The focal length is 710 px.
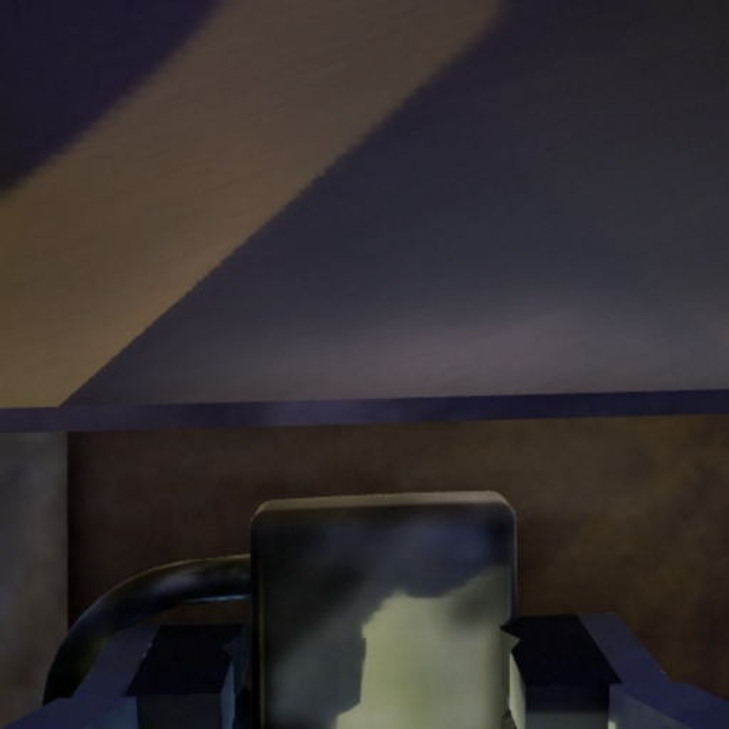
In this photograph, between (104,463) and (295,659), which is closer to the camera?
(295,659)

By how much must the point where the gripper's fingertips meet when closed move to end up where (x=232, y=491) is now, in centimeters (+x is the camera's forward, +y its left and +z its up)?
(4.2, 2.5, 1.5)

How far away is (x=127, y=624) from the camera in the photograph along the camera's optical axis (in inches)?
3.18

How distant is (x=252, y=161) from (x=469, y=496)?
8.2cm

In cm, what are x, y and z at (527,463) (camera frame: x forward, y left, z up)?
(13.1, -3.0, -1.8)

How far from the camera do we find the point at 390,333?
134 mm

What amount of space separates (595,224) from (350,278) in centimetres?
4.8

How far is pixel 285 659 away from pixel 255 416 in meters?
0.05

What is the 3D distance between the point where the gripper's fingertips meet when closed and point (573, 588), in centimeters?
5.6

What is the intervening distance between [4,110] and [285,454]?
0.281ft

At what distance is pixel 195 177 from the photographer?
136 millimetres

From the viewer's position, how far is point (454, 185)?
136mm

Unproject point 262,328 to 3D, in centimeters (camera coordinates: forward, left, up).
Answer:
(13.4, 1.9, 0.7)

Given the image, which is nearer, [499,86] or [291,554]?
[291,554]

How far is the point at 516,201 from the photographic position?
136 mm

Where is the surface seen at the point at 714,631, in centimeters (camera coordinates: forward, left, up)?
(13.0, -6.4, -4.9)

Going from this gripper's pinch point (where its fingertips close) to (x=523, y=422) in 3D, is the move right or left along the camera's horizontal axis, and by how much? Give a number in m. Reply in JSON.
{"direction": "right", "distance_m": 0.029}

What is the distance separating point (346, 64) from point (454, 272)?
0.150 feet

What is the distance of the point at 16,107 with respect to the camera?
0.14 metres

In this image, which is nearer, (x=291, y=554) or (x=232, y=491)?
(x=291, y=554)

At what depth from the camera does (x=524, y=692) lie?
0.228 ft

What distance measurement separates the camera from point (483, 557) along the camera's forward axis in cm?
8.1

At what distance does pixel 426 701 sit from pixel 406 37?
11.7 centimetres

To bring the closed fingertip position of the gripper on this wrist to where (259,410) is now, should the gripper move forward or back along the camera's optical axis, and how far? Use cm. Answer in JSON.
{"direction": "back", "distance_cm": 4.1}

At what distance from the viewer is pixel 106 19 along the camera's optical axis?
137 millimetres
